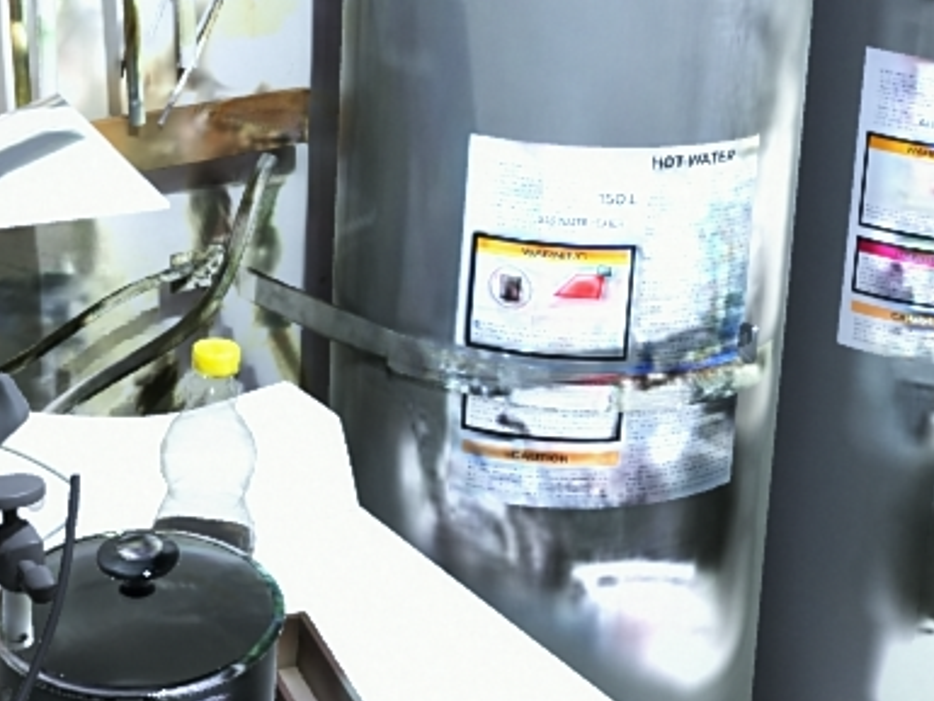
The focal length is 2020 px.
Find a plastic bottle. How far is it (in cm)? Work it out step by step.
Pixel: (219, 486)
Edge pixels: (163, 440), (256, 449)
Size in the image = sqrt((256 - 163)**2 + (449 - 440)**2) = 93 px
Actual size ~ 7.3 cm
Depth = focal length * actual size / size in the image = 2020 * 7.3 / 93 = 158.6 cm
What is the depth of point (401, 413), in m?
1.991
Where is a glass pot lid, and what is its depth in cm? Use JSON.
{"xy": [134, 648], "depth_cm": 126.5}
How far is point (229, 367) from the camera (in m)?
1.572
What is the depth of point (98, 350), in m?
2.197
